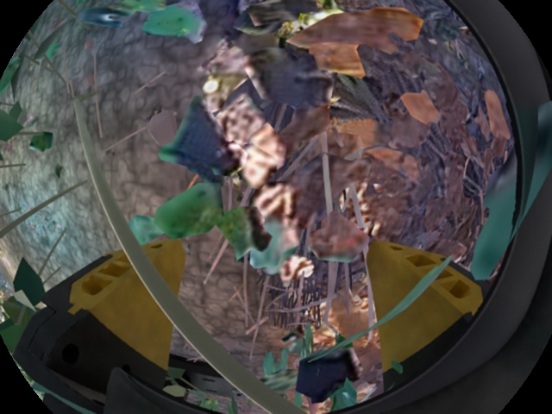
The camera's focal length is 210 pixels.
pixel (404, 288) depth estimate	6.5 centimeters
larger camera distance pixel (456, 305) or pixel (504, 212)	pixel (456, 305)
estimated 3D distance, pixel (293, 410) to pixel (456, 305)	5.7 centimeters
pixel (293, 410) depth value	1.1 centimeters
